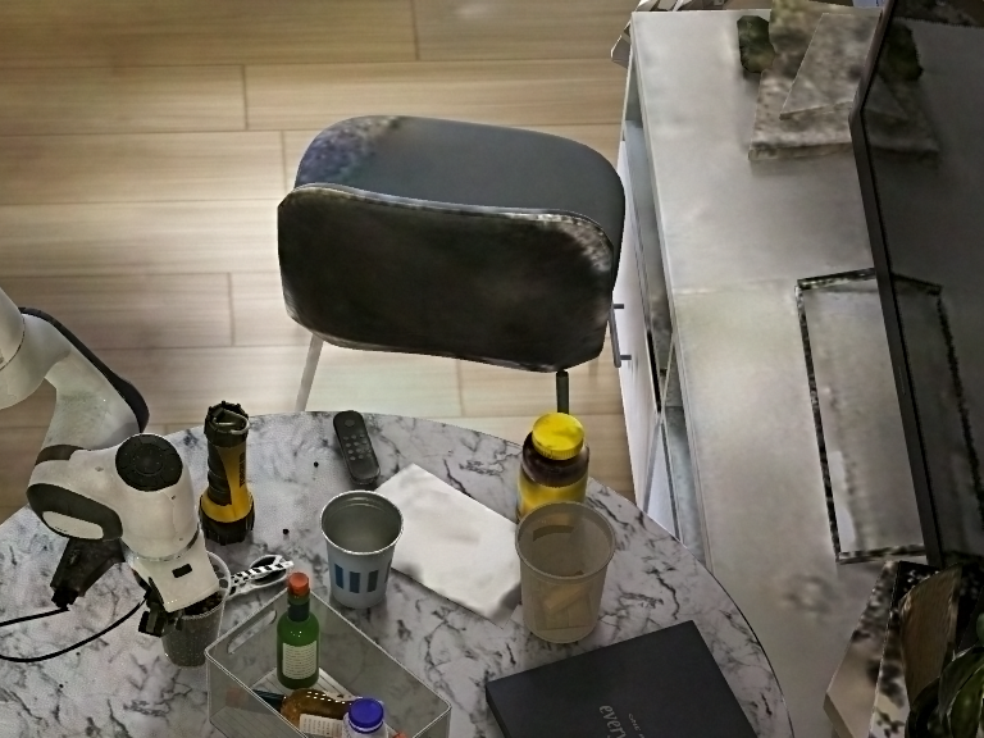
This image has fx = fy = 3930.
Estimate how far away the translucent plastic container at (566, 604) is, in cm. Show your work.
Physical size ≈ 16.9 cm
Edges: (565, 501), (565, 642)
Size in the image = 642 - 501 = 141 px
Distance from the camera = focal length · physical size / size in the image = 3930 · 16.9 / 141 = 471.0 cm
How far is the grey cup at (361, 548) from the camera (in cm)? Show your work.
Physical size ≈ 14.2 cm
Edges: (361, 491), (361, 608)
Size in the image = 608 - 491 = 117 px
Distance from the camera = focal length · physical size / size in the image = 3930 · 14.2 / 117 = 477.0 cm
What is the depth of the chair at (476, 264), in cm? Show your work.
Physical size ≈ 45.7 cm
Edges: (279, 263), (618, 266)
Size in the image = √((618 - 279)² + (266 - 263)²) = 339 px
Distance from the camera = focal length · physical size / size in the image = 3930 · 45.7 / 339 = 529.8 cm
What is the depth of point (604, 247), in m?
5.052
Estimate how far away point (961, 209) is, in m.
4.741
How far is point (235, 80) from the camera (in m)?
6.241
